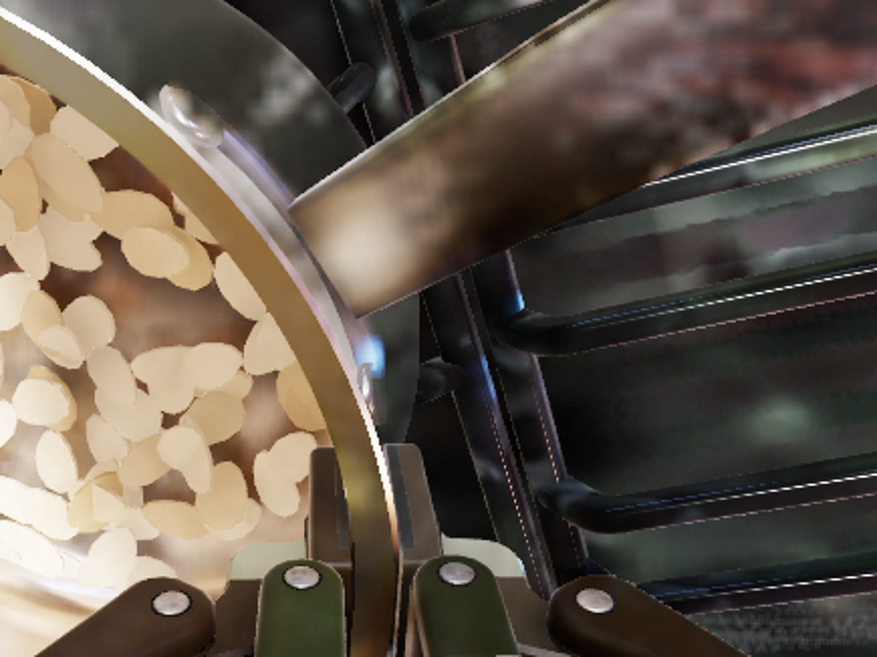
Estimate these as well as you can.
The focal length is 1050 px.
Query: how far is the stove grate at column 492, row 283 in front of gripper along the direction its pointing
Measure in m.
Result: 0.131 m
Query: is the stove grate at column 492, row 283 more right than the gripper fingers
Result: yes
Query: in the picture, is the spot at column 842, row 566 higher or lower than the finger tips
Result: lower
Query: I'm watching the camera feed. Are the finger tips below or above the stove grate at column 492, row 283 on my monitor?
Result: below
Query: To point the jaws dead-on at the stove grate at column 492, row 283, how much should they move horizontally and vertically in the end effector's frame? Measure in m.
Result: 0.046 m to the right, 0.010 m down
